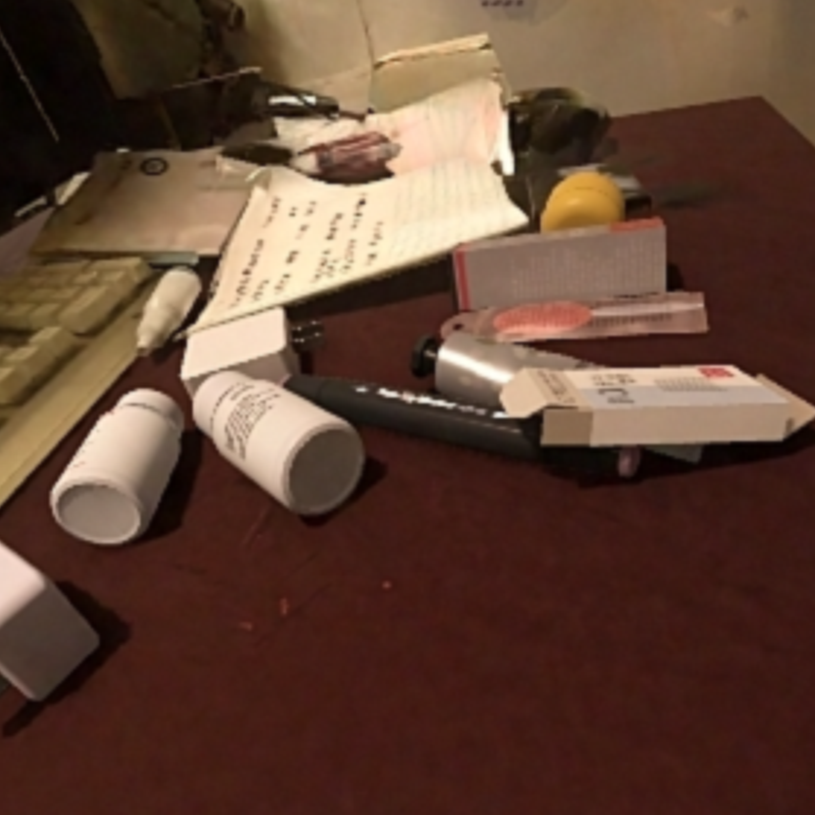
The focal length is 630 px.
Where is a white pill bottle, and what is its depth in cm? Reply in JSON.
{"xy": [109, 460], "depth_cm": 22.1}
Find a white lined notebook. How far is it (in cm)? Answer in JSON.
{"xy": [302, 229], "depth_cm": 42.5}
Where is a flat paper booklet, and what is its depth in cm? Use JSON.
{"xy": [132, 200], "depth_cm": 47.7}
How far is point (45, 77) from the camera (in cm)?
48.6
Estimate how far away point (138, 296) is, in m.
0.393
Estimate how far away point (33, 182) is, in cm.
46.9
